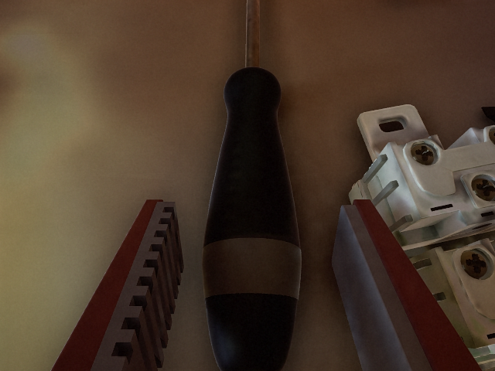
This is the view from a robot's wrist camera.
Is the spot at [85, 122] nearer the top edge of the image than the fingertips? Yes.
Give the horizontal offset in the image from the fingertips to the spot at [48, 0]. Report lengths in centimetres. left: 8.3
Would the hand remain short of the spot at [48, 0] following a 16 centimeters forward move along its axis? No.
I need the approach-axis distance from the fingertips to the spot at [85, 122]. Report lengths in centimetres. 4.6
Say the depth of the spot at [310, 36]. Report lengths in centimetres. 13.0
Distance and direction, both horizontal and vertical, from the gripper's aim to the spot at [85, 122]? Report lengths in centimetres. left: 5.7; up: 1.0
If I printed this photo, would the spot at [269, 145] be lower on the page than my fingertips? No.
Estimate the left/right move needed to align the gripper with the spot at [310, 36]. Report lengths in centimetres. right: 2.2
